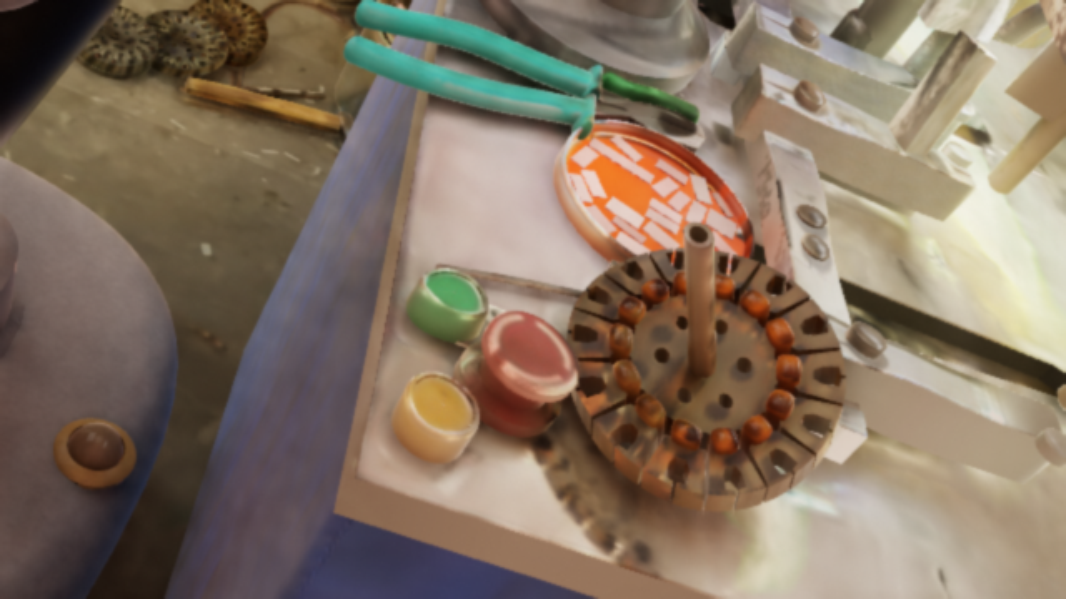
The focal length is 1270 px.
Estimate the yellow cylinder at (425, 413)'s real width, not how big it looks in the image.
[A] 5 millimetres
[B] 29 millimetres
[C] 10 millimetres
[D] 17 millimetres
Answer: B
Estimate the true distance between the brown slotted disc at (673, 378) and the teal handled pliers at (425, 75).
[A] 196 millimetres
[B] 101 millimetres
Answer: A
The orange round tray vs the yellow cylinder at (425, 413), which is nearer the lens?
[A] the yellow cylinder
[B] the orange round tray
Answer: A
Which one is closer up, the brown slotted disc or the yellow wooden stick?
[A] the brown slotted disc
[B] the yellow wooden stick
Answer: A
